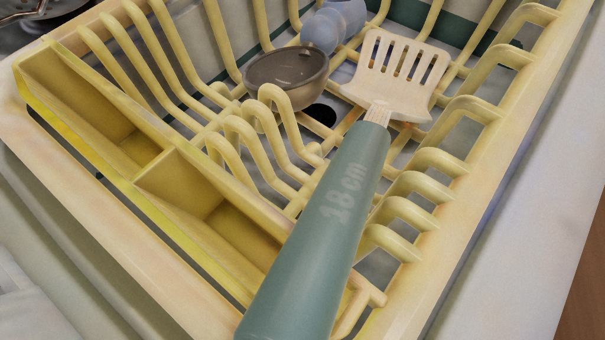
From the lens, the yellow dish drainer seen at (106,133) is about 11.6 cm away.
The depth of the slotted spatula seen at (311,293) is 4.2 cm.
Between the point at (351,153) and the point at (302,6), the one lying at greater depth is the point at (302,6).
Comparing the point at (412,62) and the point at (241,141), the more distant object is the point at (412,62).
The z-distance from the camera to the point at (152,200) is 6.9 cm.
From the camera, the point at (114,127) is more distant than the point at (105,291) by 4.7 cm.
